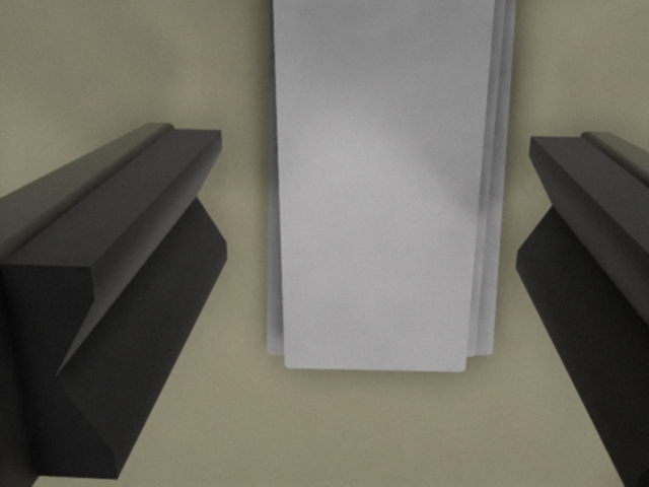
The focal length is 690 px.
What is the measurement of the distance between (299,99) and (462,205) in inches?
1.29

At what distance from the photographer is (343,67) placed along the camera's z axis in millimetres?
110

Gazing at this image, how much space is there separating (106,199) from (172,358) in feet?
0.07

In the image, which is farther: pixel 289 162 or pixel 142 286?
pixel 289 162

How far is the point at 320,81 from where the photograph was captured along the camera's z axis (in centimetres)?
11.1

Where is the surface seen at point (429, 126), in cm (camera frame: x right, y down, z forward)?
(1.7, -1.9, 11.3)

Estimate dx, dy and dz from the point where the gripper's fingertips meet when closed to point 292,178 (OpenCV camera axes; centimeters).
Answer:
(-1.3, -0.3, 0.6)

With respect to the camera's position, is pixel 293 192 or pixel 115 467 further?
pixel 293 192

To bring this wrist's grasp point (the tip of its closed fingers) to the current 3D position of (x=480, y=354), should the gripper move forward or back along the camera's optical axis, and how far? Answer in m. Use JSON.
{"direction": "forward", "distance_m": 0.023}

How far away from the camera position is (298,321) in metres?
0.13

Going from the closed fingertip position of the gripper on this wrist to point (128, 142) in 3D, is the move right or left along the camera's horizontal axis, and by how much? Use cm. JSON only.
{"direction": "left", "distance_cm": 3.4}

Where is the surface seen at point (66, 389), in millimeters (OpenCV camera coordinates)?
(-23, 13, 61)

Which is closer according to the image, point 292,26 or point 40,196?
point 40,196

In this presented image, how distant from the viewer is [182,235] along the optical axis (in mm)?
98

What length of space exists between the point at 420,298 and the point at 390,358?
0.044 ft

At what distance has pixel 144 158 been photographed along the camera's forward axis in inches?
3.51

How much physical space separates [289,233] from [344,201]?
1.1 centimetres

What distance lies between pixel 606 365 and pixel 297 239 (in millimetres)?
61

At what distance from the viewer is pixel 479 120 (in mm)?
112

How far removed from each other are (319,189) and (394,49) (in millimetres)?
26

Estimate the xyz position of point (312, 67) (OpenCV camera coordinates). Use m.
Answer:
(-0.002, -0.028, 0.110)

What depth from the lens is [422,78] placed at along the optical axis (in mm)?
110

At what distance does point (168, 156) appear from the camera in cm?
9.0

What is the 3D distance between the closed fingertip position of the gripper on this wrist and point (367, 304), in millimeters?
24

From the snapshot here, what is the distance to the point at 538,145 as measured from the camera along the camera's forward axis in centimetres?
9.8
